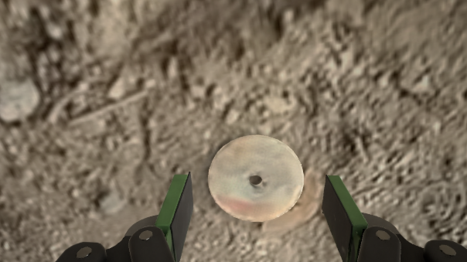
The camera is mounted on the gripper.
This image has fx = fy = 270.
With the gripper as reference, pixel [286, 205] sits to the right.
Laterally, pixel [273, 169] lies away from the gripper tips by 1 centimetre right.
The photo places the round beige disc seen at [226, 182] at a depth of 16 centimetres.
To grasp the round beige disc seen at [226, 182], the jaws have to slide left.
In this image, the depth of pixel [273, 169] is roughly 15 centimetres.
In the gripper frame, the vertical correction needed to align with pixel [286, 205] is 2 centimetres down.
